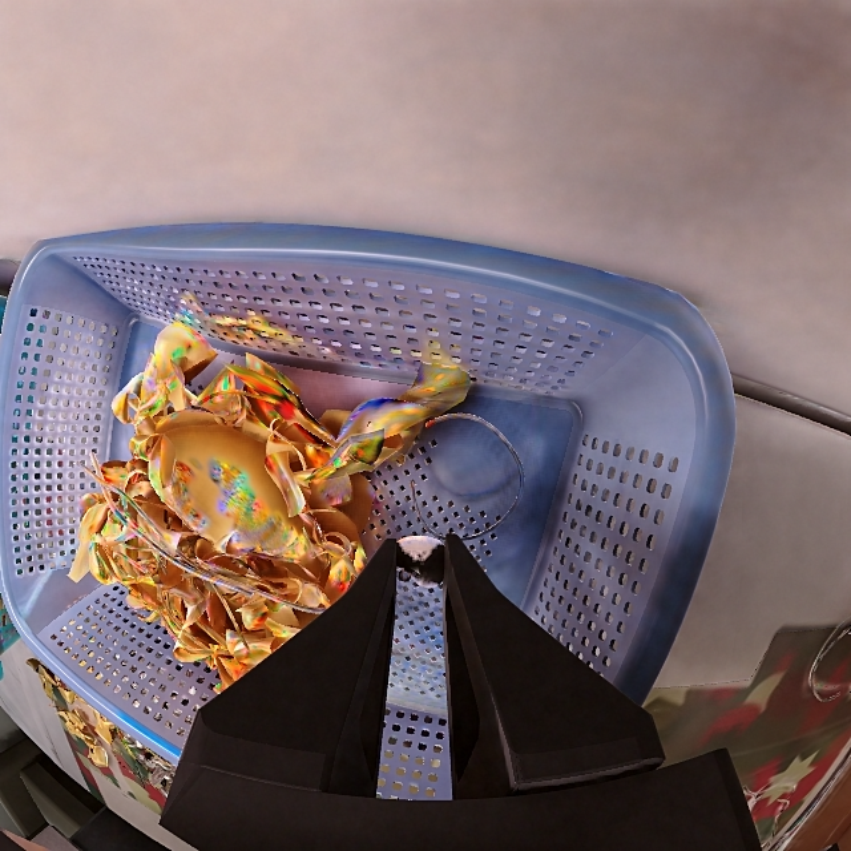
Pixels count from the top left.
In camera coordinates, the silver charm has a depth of 0.11 metres.
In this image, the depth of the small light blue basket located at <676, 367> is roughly 0.09 metres.
